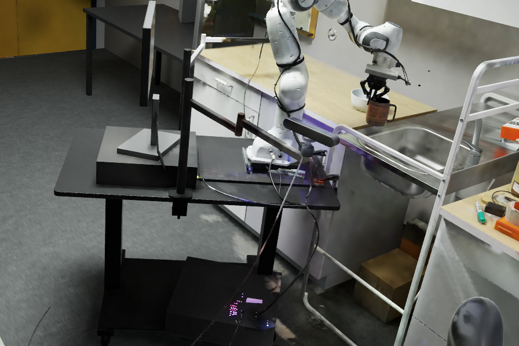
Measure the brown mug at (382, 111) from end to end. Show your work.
Real size ~ 12.6 cm
Endpoints: (366, 109), (395, 114)
Size in the image = sqrt((395 - 366)**2 + (114 - 109)**2) = 29 px
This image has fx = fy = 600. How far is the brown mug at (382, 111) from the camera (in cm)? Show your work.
Distance = focal length * real size / size in the image = 600 * 12.6 / 29 = 260.7 cm
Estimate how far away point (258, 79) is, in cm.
311.9
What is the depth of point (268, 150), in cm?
246.2
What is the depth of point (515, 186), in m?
2.171
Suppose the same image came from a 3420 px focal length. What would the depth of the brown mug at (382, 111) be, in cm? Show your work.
Distance = focal length * real size / size in the image = 3420 * 12.6 / 29 = 1485.9 cm
